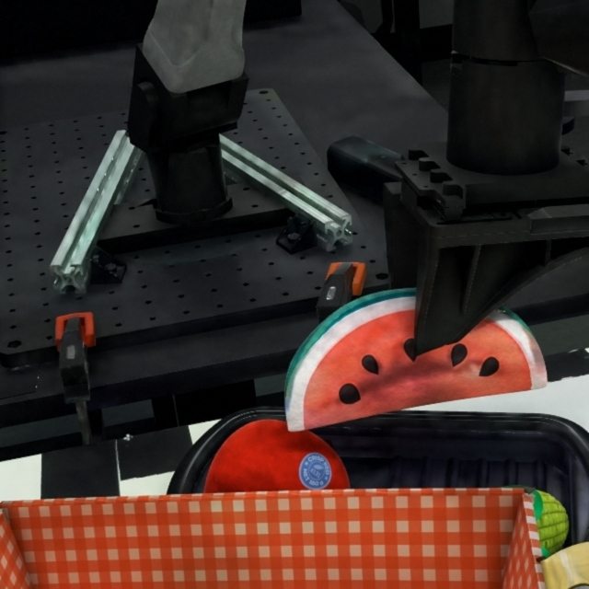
* **farther of the surface at (401, 376) and the surface at (223, 367):** the surface at (223, 367)
* **farther target (the surface at (403, 401), the surface at (122, 467)):** the surface at (122, 467)
* **front-most of the surface at (292, 149), the surface at (333, 82):** the surface at (292, 149)
* **measured distance the surface at (292, 149) to the surface at (333, 82):** 21.7cm
* **range to the surface at (59, 200):** 106.1cm
* **measured distance the surface at (401, 376) to the surface at (403, 401):** 1.7cm
